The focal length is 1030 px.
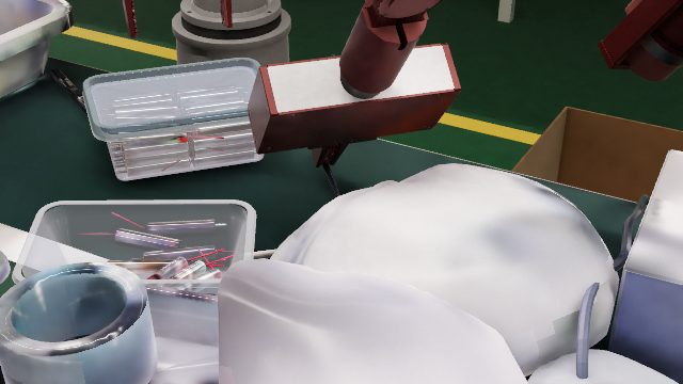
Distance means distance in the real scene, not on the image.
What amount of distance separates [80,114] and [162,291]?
0.461 metres

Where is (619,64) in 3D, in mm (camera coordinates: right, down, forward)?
(260, -119, 966)

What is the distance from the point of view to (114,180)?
0.989 metres

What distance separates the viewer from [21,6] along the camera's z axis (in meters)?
1.182

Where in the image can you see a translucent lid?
(105,100)

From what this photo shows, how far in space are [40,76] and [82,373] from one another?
62.9cm

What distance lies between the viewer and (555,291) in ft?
2.248

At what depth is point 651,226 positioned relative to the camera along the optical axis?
0.745m

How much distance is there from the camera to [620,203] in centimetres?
96.6

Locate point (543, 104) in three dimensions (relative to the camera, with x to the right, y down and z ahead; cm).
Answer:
(54.8, -23.9, 279.5)

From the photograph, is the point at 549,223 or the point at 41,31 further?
the point at 41,31

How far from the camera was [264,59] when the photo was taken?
53.75 inches

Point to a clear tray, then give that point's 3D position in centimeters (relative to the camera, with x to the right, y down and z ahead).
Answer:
[127, 159], at (-20.1, -3.1, 97.0)

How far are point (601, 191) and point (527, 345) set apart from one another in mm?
1202

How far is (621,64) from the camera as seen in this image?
0.967 metres

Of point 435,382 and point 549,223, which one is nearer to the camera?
point 435,382

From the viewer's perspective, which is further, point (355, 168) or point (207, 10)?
point (207, 10)

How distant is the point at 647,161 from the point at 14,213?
3.803ft

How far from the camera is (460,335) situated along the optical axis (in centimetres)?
60.2
